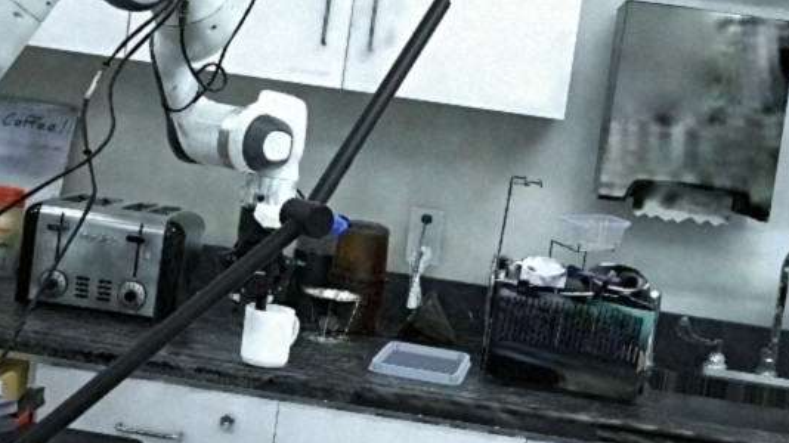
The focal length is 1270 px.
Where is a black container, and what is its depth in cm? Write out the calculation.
Pixel: (534, 318)
Edges: (490, 324), (646, 350)
Span in pixels = sqrt((646 - 490)**2 + (350 - 324)**2) = 158 px
Physical span ~ 26.0 cm
Depth = focal length * physical span / span in pixels = 1270 * 26.0 / 158 = 209.0 cm
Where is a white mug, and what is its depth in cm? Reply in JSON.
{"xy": [271, 331], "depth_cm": 200.3}
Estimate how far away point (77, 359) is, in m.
2.032
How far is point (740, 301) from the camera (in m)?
2.567
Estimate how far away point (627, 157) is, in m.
2.366
